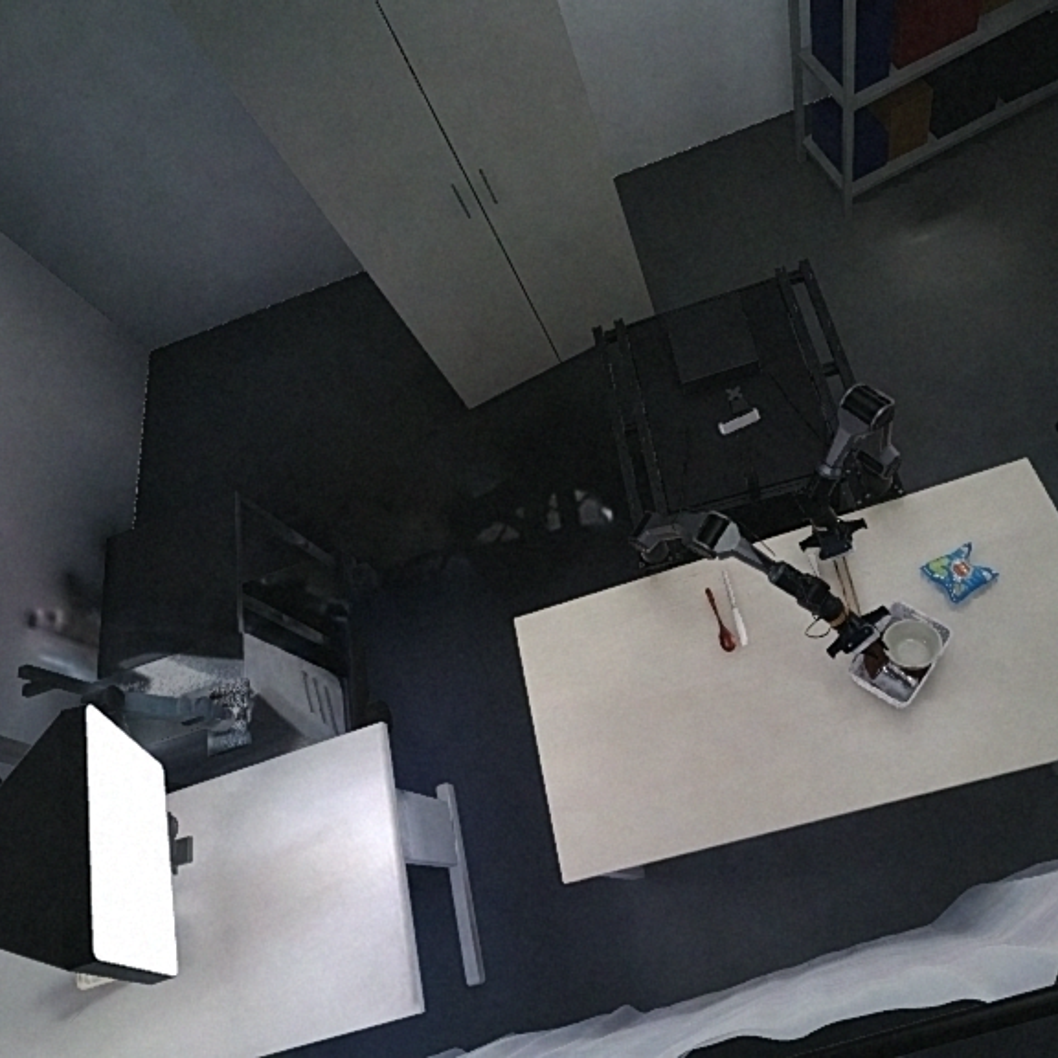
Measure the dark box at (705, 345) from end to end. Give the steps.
True size: about 22.7 cm
Opposite edges: (674, 356), (749, 332)
Apparent size = sqrt((749 - 674)^2 + (356 - 332)^2) = 79 px
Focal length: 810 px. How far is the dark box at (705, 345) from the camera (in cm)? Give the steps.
Depth = focal length * true size / apparent size = 810 * 22.7 / 79 = 232.7 cm
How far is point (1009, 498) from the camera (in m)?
2.017
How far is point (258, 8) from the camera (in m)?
2.026
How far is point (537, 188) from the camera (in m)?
2.738
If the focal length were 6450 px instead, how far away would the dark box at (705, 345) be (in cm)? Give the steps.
Depth = focal length * true size / apparent size = 6450 * 22.7 / 79 = 1853.4 cm
